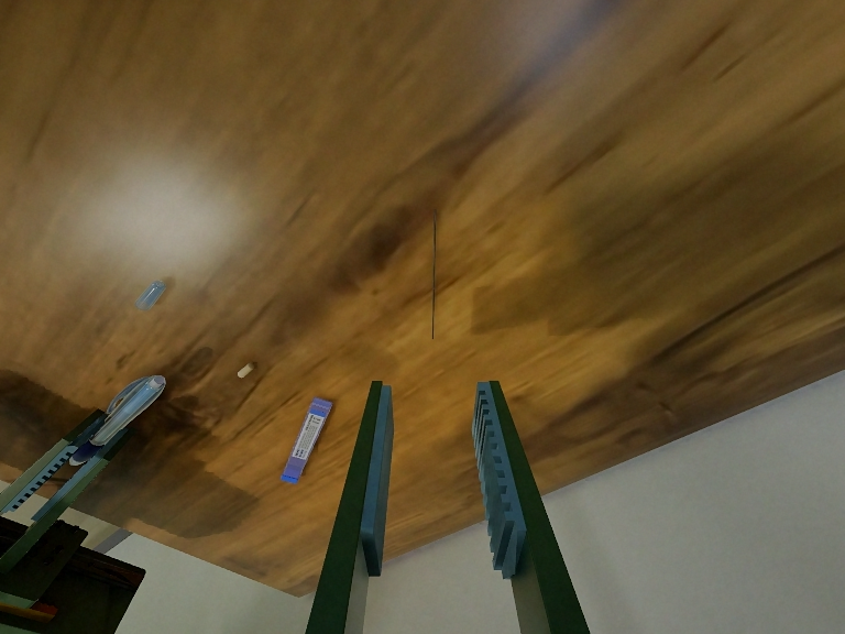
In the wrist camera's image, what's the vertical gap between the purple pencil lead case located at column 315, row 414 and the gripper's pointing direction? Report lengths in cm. down 5.0 centimeters
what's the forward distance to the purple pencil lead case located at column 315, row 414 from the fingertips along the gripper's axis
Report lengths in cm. 4.2 centimeters
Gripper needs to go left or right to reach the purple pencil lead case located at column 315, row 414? left
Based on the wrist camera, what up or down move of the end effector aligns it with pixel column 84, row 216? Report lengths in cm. up 5.4 centimeters
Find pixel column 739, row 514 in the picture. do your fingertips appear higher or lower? higher
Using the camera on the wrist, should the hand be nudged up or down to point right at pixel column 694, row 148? up
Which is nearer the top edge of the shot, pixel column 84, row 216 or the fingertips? pixel column 84, row 216
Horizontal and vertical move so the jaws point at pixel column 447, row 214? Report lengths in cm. right 0.5 centimeters; up 5.5 centimeters
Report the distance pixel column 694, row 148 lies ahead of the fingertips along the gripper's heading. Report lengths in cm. 4.7 centimeters
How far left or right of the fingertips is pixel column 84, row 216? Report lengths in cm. left 13.7 centimeters
